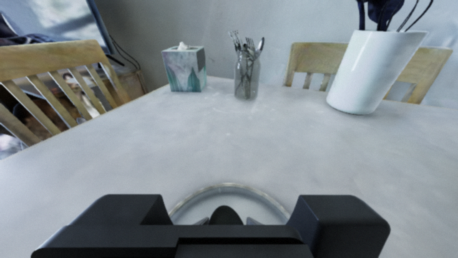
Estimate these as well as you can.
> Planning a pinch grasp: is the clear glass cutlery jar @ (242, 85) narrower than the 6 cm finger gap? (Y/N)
N
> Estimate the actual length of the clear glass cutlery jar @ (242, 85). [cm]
13.2 cm
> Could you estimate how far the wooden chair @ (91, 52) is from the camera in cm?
66.3 cm
